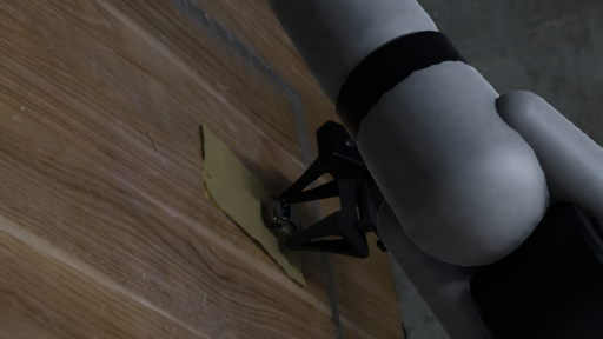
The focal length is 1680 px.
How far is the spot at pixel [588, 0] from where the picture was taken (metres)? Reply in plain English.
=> 2.03 m.
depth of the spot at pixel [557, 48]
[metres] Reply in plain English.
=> I'd say 2.03 m.
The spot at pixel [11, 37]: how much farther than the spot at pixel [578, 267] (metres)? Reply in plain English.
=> Close to 0.57 m.
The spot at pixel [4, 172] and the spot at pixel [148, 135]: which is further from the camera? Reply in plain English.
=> Looks like the spot at pixel [148, 135].
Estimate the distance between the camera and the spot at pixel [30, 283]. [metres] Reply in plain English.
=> Approximately 1.19 m.
